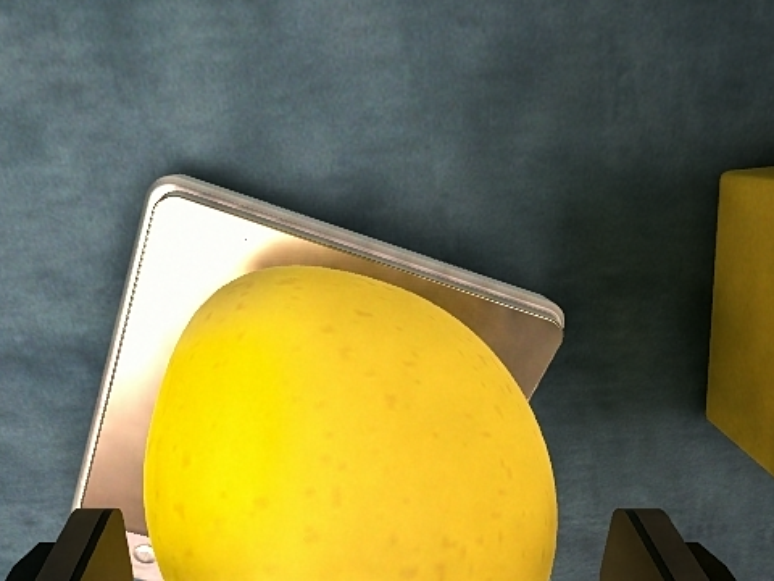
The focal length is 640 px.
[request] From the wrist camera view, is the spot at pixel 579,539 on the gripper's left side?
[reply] no
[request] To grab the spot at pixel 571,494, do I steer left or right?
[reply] Confirmed: right.
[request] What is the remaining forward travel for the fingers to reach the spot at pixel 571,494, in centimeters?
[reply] Around 6.2 cm forward.
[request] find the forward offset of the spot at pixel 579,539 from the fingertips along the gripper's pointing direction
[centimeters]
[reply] Something like 6.2 cm.
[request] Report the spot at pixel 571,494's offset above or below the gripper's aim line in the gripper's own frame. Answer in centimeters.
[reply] Shift 4.8 cm down.
